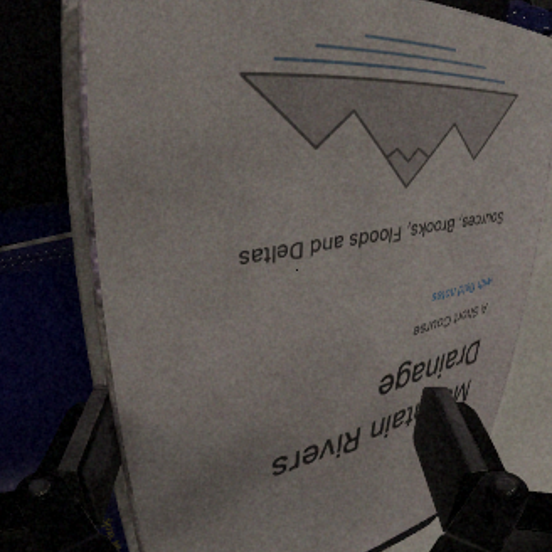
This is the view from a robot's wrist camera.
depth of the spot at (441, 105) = 148 millimetres
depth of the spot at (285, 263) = 139 millimetres
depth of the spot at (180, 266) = 124 millimetres
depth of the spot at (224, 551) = 171 millimetres
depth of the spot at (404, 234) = 158 millimetres
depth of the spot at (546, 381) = 433 millimetres
